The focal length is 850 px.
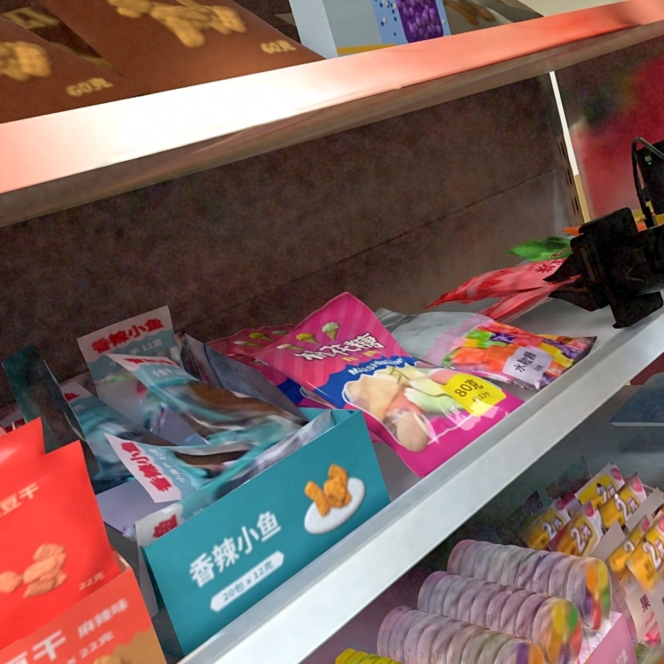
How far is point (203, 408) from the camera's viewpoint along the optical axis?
1.951ft

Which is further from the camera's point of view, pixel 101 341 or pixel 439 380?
pixel 439 380

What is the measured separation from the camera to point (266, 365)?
74.7 centimetres

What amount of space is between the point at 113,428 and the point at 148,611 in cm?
15.7

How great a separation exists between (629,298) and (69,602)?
57.3 cm

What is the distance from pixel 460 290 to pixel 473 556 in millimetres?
286

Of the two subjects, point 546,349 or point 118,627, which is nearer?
point 118,627

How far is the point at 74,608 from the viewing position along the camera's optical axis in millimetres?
426

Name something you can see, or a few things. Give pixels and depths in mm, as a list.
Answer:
- snack packets [250, 419]: 596 mm

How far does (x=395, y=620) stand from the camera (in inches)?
30.53

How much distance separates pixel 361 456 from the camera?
0.576 metres

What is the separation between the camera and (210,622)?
0.489m

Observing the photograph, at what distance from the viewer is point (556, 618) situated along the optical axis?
72.6cm

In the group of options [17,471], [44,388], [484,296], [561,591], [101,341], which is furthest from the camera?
[484,296]

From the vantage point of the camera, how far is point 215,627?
49.2cm

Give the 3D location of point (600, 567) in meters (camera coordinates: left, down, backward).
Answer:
(-0.248, 0.218, -0.789)

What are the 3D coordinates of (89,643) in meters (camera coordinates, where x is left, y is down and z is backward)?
(0.123, 0.157, -0.430)

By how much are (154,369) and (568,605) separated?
1.371ft
